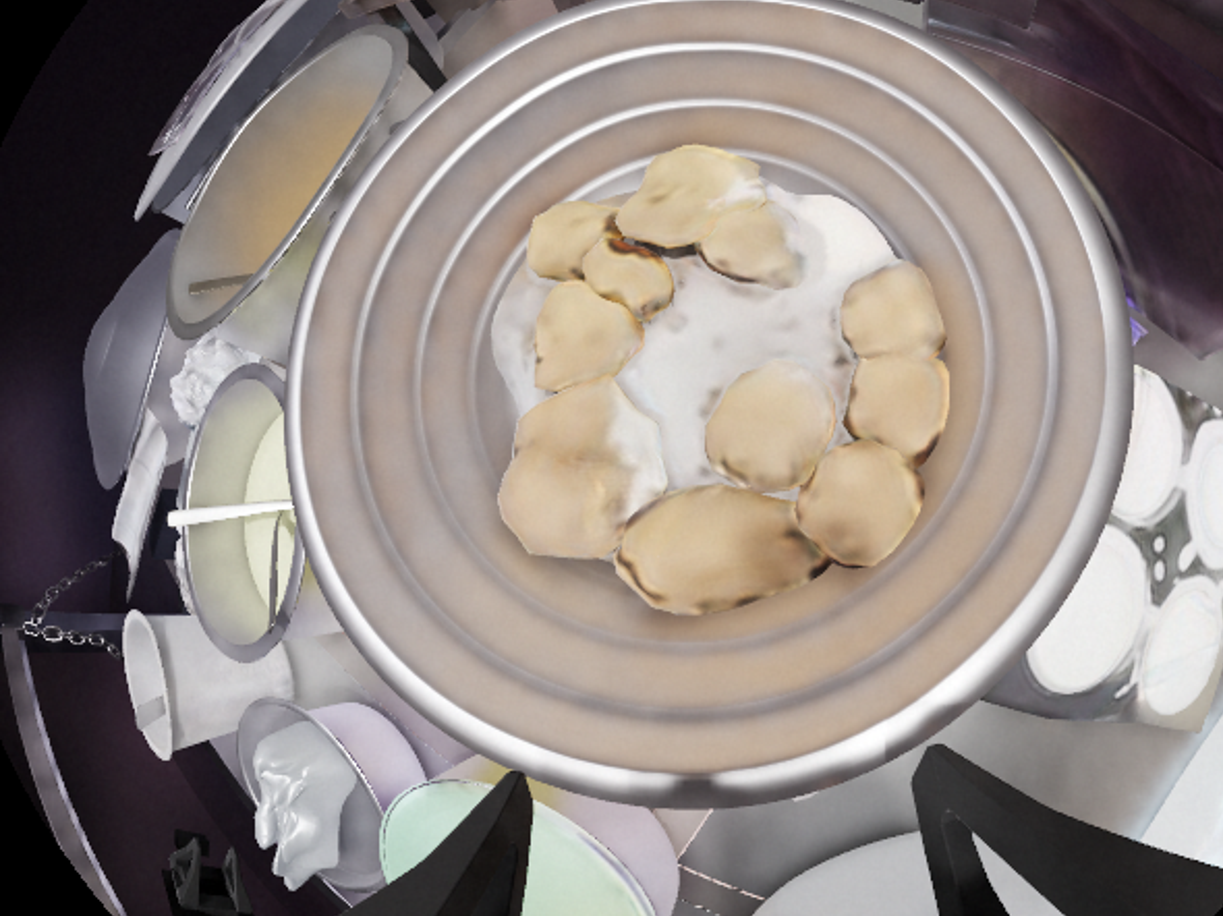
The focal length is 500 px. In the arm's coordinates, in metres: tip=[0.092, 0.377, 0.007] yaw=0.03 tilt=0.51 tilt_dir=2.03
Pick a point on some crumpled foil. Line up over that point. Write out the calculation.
Crumpled foil: pixel (305, 784)
Where the gripper would land: (754, 681)
Gap right in the image: about -0.371 m
Gap up in the image: about -0.187 m
Image right, in the arm's axes = (cos(yaw), sin(yaw)) = (cos(0.03), sin(0.03)) = (1.000, 0.030)
Image up, in the arm's axes = (-sin(yaw), cos(yaw)) = (-0.030, 1.000)
Move = gap right * image right + gap up * image up = -0.371 * (1.000, 0.030) + (-0.187) * (-0.030, 1.000) = (-0.365, -0.198) m
Goal = tip + move = (0.092, 0.377) + (-0.365, -0.198) = (-0.273, 0.179) m
Distance to move = sqrt((-0.365)^2 + (-0.198)^2) = 0.415 m
Lined up before moving (within 0.02 m)? 0.415 >= 0.02, so no
